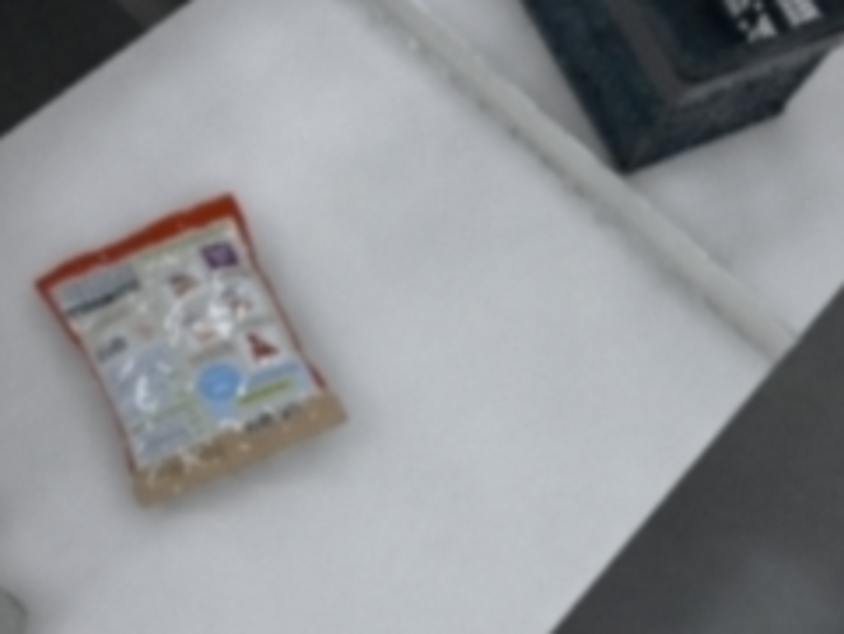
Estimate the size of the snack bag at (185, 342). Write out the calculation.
Real size ≈ 21.5 cm
Edge pixels: (133, 231), (244, 465)
Size in pixels = √((244 − 133)² + (465 − 231)²) = 259 px
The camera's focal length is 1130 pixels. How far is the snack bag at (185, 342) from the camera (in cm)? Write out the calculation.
Depth = focal length × real size / size in pixels = 1130 × 21.5 / 259 = 93.8 cm
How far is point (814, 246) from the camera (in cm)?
110.4
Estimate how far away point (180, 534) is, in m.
0.88
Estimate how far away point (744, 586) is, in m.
1.81
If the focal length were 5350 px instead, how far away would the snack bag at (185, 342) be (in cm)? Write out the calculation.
Depth = focal length × real size / size in pixels = 5350 × 21.5 / 259 = 444.1 cm
